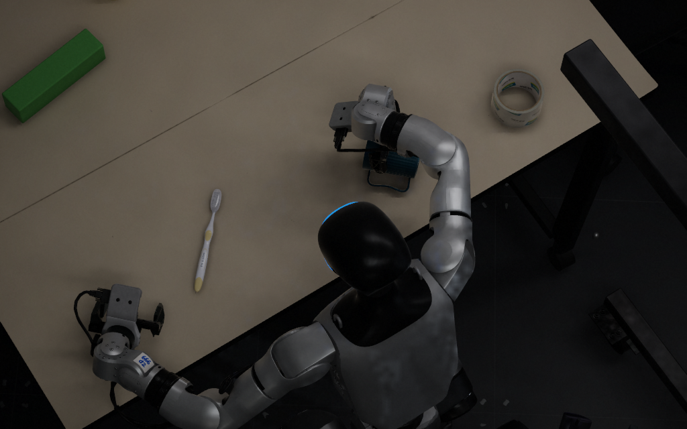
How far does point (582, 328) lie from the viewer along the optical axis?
4.100m

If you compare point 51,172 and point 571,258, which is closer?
point 51,172

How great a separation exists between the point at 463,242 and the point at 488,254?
3.861ft

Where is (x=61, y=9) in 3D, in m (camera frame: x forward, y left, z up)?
(3.499, 0.511, 0.371)

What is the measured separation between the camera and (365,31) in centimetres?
349.1

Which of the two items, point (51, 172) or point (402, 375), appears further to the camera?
point (51, 172)

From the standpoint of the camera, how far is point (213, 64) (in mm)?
3457

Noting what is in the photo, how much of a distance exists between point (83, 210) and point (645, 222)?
4.615ft

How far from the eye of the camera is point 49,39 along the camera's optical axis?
347.3 cm

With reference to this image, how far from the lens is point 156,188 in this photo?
3355mm

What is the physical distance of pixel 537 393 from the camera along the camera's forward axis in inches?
159.00

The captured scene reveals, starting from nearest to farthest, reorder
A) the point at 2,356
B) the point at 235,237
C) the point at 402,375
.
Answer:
the point at 402,375
the point at 235,237
the point at 2,356

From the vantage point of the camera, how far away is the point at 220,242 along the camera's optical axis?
3314mm

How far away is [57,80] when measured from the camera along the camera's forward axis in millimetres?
3384

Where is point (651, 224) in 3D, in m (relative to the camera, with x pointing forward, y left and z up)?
(4.202, -0.670, -0.023)

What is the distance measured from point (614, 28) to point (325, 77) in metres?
0.703

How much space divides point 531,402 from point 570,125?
823 millimetres
